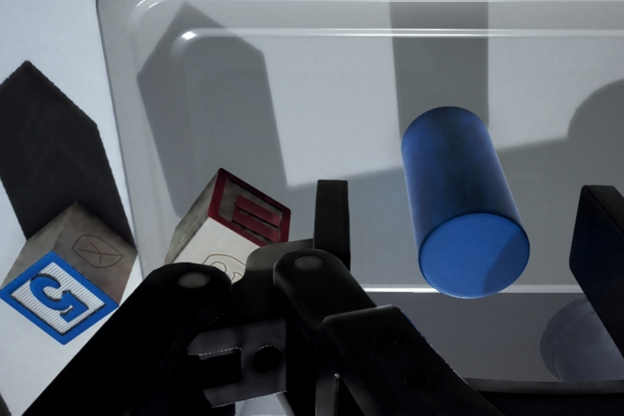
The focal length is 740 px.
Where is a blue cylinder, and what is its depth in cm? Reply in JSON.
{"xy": [441, 144], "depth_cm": 22.0}
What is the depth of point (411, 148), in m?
0.231
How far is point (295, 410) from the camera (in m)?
0.124
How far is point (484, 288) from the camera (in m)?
0.202
